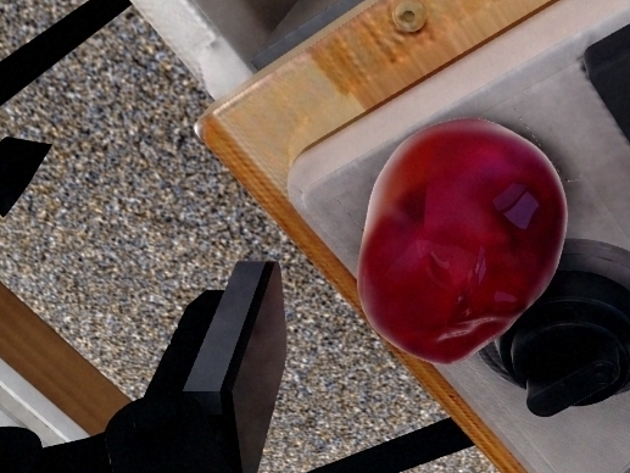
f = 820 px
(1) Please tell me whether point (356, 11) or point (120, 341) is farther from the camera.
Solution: Point (120, 341)
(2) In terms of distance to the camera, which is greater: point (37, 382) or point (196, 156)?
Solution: Point (196, 156)
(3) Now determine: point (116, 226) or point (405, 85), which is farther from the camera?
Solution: Point (116, 226)
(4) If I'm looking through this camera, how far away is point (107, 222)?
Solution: 947 millimeters
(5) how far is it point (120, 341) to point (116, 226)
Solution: 179 millimeters
